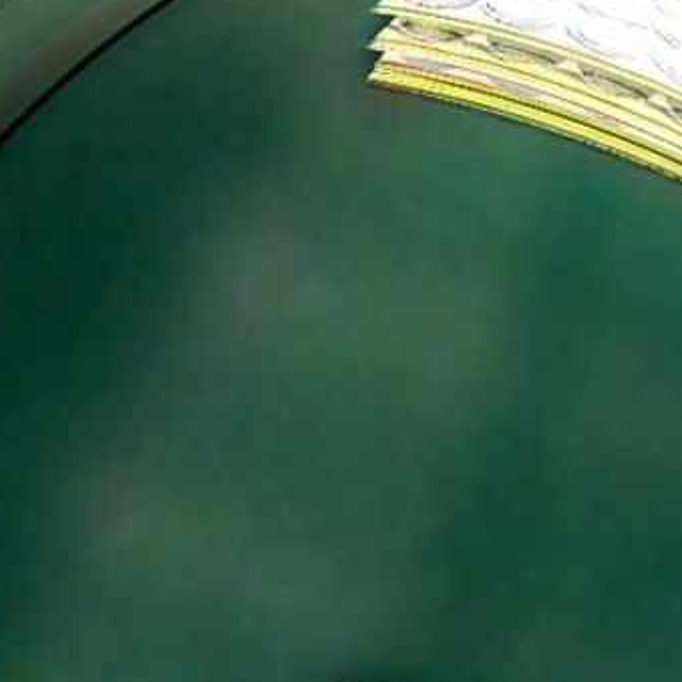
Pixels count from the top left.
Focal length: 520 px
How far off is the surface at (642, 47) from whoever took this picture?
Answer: 15.3 cm
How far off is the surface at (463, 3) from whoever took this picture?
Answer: 17.6 cm
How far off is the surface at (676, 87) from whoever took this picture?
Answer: 14.6 cm
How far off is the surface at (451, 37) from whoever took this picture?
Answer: 17.1 cm
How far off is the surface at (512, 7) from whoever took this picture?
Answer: 16.5 cm
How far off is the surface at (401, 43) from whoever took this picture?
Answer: 17.4 cm
